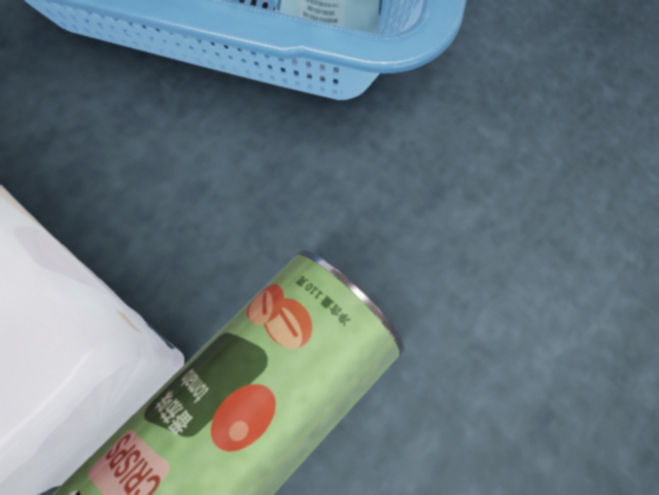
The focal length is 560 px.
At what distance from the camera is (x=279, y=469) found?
0.235 metres

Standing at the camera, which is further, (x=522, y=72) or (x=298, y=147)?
(x=522, y=72)

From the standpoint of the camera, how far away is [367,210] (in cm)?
32.8

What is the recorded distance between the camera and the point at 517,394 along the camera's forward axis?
30.5 centimetres

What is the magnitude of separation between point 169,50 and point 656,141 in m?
0.300

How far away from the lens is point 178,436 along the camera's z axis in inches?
8.82

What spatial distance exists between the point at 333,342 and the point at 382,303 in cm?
8.2

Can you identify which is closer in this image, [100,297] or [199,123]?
[100,297]

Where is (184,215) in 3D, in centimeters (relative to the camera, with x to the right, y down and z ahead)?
(-8.2, -1.8, 32.0)

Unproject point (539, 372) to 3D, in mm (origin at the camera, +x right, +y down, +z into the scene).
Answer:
(115, 68, 309)

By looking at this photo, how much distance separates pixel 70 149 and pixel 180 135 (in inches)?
2.48

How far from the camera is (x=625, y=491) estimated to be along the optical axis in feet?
0.967

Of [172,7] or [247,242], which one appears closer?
[172,7]

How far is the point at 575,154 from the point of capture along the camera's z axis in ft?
1.136

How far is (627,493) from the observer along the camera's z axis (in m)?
0.294

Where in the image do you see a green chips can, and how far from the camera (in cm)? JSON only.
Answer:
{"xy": [258, 372], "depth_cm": 23.1}

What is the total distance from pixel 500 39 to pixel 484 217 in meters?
0.123

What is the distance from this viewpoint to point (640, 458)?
30.0 cm
